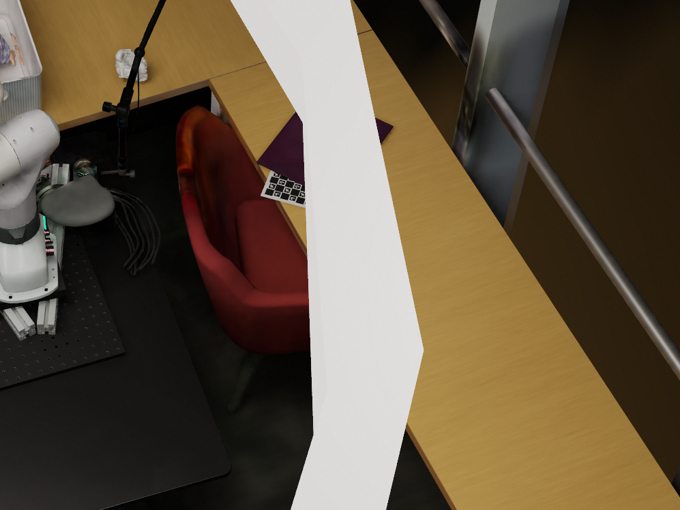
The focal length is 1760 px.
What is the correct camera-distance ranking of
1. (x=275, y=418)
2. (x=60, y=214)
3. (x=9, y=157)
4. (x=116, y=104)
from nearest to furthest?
1. (x=9, y=157)
2. (x=60, y=214)
3. (x=116, y=104)
4. (x=275, y=418)

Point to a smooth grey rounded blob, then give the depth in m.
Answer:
(80, 205), 4.045 m

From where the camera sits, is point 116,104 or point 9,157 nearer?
point 9,157

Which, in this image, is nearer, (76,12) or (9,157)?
(9,157)

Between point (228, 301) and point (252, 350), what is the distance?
0.941ft

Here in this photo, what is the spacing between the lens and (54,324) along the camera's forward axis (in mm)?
3907

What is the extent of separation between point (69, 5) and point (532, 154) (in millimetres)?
1296

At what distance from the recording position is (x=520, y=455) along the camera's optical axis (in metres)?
3.87

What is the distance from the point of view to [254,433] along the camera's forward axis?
471.7 centimetres

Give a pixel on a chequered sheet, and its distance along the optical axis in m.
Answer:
(292,189), 4.263 m

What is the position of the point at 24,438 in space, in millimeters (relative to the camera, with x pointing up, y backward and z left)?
(-394, -3792, 679)

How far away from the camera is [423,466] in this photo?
469.7 cm

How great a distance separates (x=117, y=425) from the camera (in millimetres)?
3828

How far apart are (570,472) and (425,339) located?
0.46m

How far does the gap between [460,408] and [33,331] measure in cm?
96.6

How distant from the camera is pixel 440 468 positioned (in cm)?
383.3

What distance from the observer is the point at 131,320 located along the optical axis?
157.08 inches

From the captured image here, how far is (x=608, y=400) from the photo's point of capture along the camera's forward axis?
3.97 m

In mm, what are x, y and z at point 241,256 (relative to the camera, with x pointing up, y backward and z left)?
(-3, -4554, 254)
